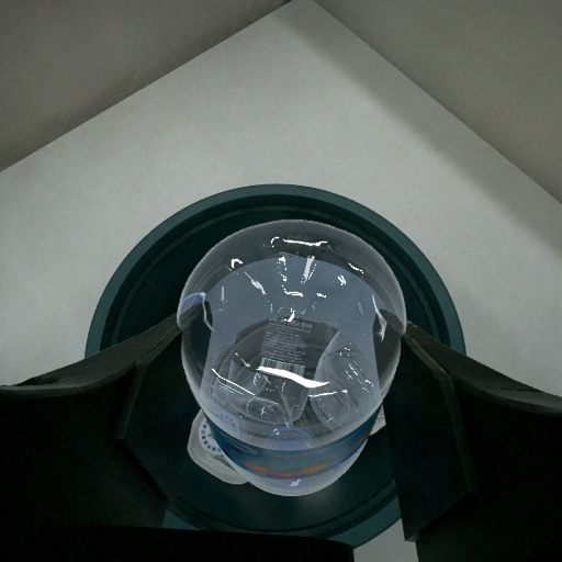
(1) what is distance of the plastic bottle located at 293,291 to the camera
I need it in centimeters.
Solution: 13.0 cm
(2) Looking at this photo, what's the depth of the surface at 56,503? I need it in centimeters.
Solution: 6.4 cm
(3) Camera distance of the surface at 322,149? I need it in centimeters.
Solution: 62.3 cm
